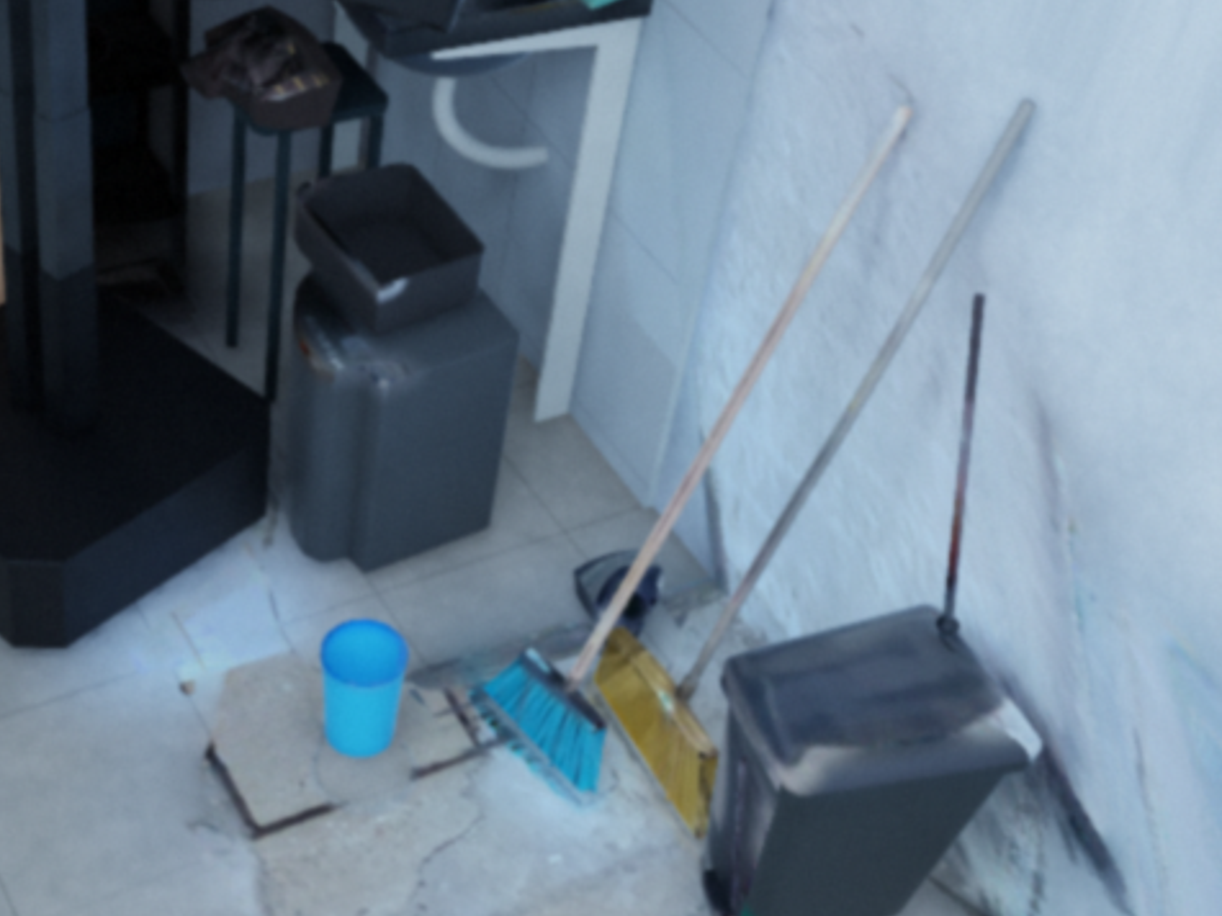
> Let me know whether the dark grey bin at [847, 752] exceeds 0.8 feet in width.
[1] Yes
[2] No
1
> Let me know whether the blue bucket at [364, 665] exceeds 0.2 feet in width.
[1] No
[2] Yes
2
> Please tell me the depth of the dark grey basin as seen from the camera.
[1] 5 feet
[2] 4 feet
[3] 8 feet
[4] 12 feet
4
> What is the true 3D distance from the dark stick at [950, 623] to the blue bucket at [364, 665]?
[1] 3 feet
[2] 2 feet
1
> How far does the dark grey basin at [364, 230] sit from the dark grey bin at [847, 752]?
[1] 3 feet
[2] 5 feet
2
